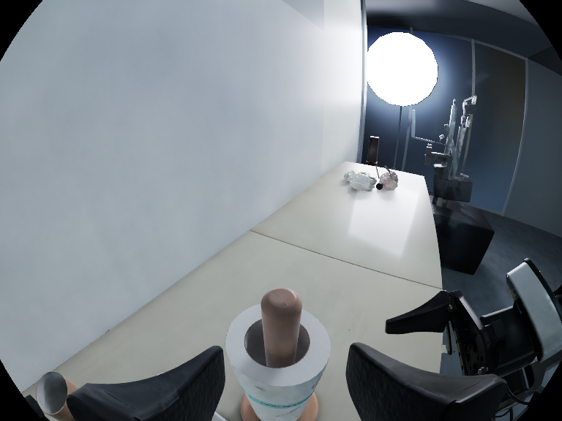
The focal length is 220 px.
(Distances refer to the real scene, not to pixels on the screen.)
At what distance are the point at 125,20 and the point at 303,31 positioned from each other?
2.624 feet

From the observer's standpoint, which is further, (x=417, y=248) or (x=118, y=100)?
(x=417, y=248)

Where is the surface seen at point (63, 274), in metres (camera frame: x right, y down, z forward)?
(-0.427, 0.126, 0.264)

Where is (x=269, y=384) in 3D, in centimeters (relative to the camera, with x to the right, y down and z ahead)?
(-0.8, 11.7, 11.4)

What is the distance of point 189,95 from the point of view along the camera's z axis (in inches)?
17.48

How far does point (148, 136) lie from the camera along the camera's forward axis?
387 mm

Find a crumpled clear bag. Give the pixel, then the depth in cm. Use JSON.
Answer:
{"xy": [359, 178], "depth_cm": 114.3}

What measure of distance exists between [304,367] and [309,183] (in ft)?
3.681

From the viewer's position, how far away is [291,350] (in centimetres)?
13.9

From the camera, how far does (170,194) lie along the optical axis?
1.569 ft

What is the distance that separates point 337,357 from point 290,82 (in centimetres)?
93.0

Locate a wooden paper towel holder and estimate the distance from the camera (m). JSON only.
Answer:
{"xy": [274, 310], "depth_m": 0.118}

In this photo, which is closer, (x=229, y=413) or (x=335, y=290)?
(x=229, y=413)

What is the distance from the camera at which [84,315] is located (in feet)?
1.001

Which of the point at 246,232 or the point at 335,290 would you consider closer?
the point at 335,290

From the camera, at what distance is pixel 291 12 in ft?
2.136

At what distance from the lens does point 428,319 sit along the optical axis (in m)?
0.167

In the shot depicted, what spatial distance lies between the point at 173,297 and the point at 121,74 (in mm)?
532

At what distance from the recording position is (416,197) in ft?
3.584
